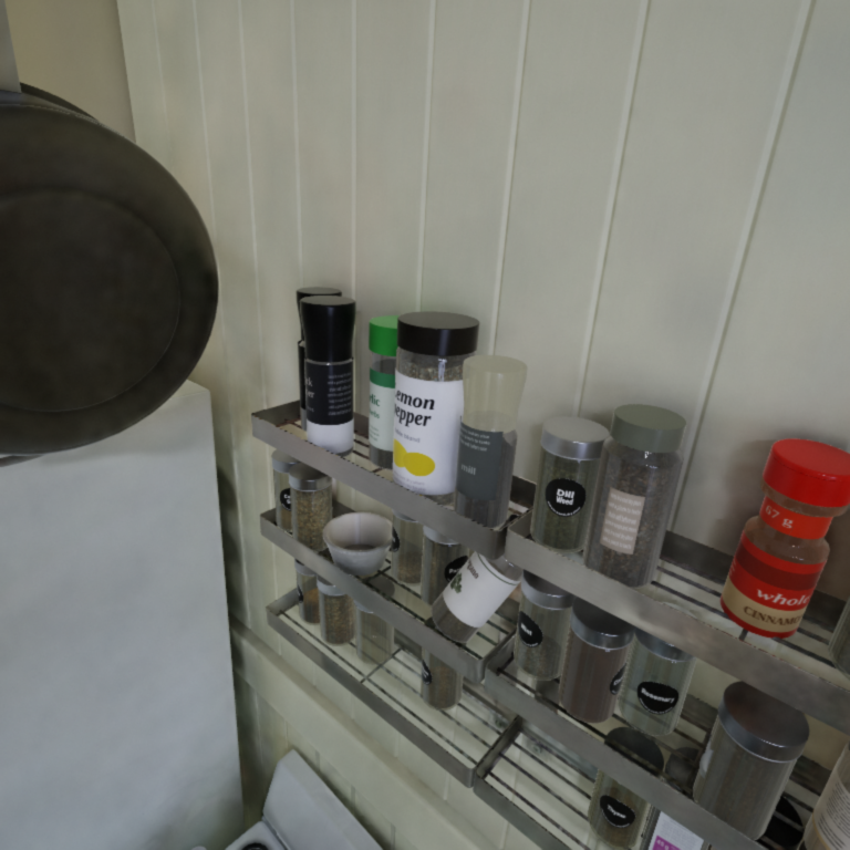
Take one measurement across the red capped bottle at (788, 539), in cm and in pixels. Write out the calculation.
Real size ≈ 12.0 cm
Edges: (756, 633), (822, 442)
Size in the image = √((822 − 756)² + (633 − 442)²) = 202 px
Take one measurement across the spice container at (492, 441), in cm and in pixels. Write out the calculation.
Real size ≈ 4.3 cm
Edges: (458, 437), (516, 444)
Size in the image = √((516 − 458)² + (444 − 437)²) = 58 px
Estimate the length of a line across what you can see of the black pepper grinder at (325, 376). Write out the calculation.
Real size ≈ 4.3 cm
Edges: (305, 376), (353, 376)
Size in the image = 353 − 305 = 48 px
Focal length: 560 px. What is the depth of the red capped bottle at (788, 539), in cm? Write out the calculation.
Distance = focal length × real size ÷ size in the image = 560 × 12.0 ÷ 202 = 33.3 cm
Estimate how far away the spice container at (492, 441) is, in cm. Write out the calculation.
Distance = focal length × real size ÷ size in the image = 560 × 4.3 ÷ 58 = 41.5 cm
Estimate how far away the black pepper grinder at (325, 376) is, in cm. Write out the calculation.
Distance = focal length × real size ÷ size in the image = 560 × 4.3 ÷ 48 = 50.2 cm
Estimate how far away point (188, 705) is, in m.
0.802
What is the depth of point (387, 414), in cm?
48.9
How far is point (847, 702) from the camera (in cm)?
27.7
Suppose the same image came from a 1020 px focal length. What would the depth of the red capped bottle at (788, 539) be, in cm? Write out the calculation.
Distance = focal length × real size ÷ size in the image = 1020 × 12.0 ÷ 202 = 60.6 cm
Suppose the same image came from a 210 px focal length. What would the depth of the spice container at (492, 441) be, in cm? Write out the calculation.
Distance = focal length × real size ÷ size in the image = 210 × 4.3 ÷ 58 = 15.6 cm
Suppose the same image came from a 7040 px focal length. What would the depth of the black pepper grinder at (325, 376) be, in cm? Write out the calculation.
Distance = focal length × real size ÷ size in the image = 7040 × 4.3 ÷ 48 = 630.7 cm
